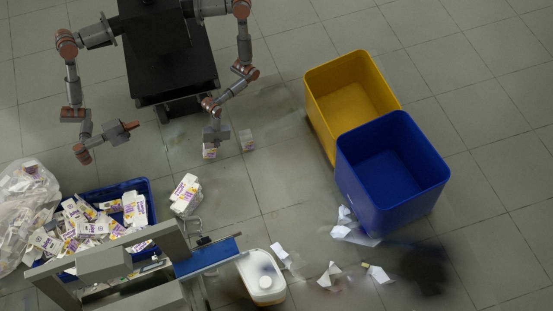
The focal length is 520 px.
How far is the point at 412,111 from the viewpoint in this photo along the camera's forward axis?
9.865 ft

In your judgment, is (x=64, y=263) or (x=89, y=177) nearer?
(x=64, y=263)

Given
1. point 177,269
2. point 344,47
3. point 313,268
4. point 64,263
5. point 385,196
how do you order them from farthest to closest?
point 344,47, point 385,196, point 313,268, point 177,269, point 64,263

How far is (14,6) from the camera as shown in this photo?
11.956ft

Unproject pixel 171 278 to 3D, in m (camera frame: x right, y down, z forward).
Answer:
(-0.480, 0.561, 2.365)

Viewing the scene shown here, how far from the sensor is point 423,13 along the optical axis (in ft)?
11.117

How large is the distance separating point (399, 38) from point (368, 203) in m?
1.367

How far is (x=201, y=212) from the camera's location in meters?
2.758

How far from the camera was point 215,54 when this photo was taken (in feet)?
10.874

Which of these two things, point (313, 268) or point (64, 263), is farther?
point (313, 268)

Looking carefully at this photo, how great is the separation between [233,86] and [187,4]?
45.5 centimetres

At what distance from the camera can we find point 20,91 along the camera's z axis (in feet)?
10.668

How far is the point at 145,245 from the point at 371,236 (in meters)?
1.123

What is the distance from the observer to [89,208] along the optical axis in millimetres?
2657

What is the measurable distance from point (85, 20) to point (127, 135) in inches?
60.28

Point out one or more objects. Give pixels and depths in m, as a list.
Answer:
- white paper strip (333, 270): 2.541 m
- juice carton (84, 209): 2.709 m
- machine (101, 264): 1.926 m
- clear plastic bag (20, 188): 2.540 m

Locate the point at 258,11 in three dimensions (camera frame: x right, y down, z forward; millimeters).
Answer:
(-120, -965, 3482)

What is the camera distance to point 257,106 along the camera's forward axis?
3.088 m
